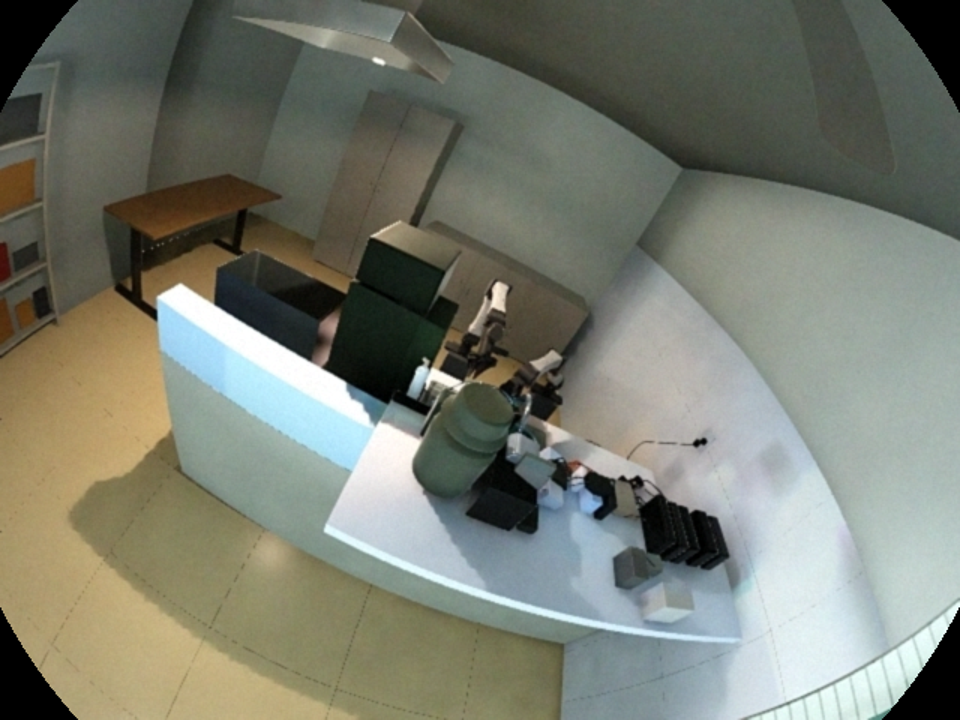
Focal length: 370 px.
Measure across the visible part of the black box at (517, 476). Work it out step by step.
Real span ≈ 23.4 cm
Edge pixels: (484, 522), (539, 446)
Apparent span = √((539 - 484)² + (522 - 446)²) = 94 px
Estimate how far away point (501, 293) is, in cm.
159.7
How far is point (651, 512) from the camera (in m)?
1.076
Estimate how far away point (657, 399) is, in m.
2.132
